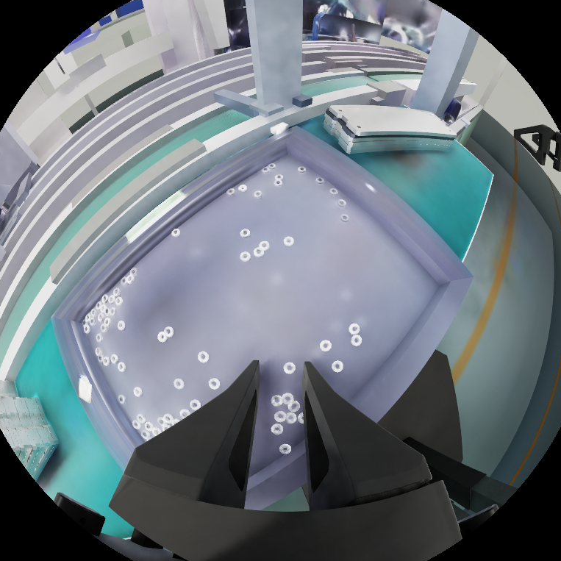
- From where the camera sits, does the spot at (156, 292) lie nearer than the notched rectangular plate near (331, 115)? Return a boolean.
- True
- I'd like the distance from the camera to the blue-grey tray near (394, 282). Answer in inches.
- 5.0 inches
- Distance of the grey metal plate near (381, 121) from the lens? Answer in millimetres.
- 155 millimetres
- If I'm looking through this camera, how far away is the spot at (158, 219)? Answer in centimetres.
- 13.4 centimetres
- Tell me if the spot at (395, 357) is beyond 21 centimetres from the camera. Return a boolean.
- False
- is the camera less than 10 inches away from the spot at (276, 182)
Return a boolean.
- True
